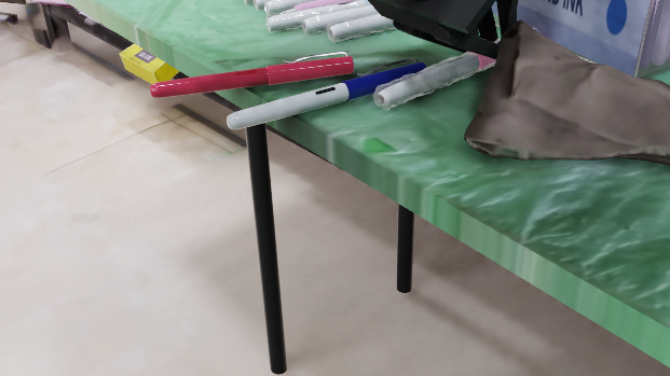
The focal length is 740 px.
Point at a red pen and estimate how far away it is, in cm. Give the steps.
Position in the image: (329, 66)
Edge pixels: (150, 90), (353, 61)
Span in the image = sqrt((353 - 150)^2 + (90 - 61)^2) = 205 px
Real span ≈ 13.8 cm
Depth = focal length * real span / span in the image = 740 * 13.8 / 205 = 49.8 cm
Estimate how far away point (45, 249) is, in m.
1.20
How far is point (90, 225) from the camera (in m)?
1.25
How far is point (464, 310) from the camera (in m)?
1.00
